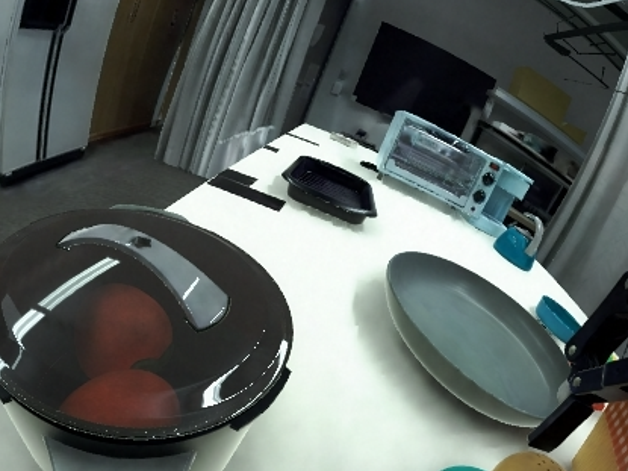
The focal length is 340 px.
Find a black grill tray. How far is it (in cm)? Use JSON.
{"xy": [318, 182], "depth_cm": 62.2}
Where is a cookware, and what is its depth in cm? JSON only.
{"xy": [194, 312], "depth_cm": 9.4}
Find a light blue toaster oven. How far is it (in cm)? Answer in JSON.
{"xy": [422, 162], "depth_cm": 82.0}
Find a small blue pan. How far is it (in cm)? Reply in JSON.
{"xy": [551, 318], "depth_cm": 42.9}
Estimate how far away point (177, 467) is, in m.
0.07
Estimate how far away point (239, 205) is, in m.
0.41
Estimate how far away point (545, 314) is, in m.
0.44
